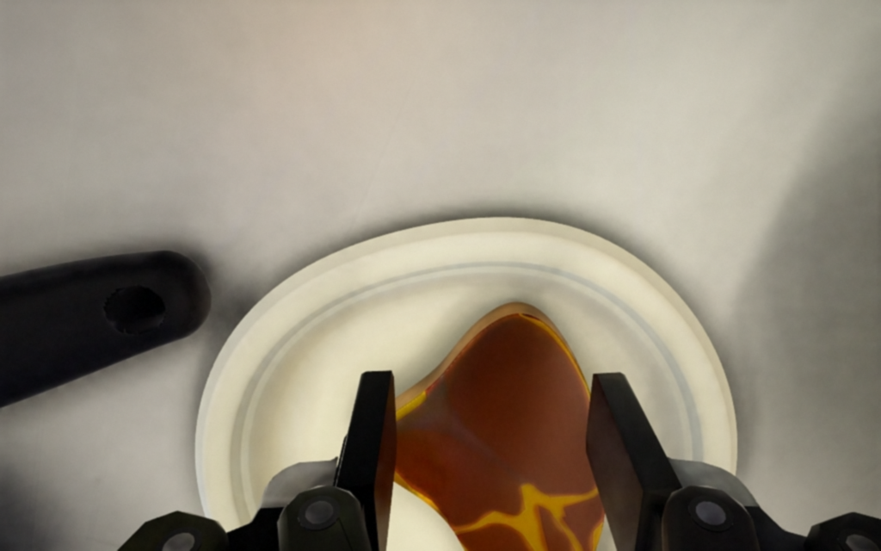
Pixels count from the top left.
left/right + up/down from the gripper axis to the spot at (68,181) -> 11.4cm left; 3.7cm up
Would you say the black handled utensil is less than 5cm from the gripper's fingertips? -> no
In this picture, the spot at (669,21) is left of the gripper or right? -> right
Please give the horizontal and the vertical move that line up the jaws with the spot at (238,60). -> 6.4cm left; 6.8cm up
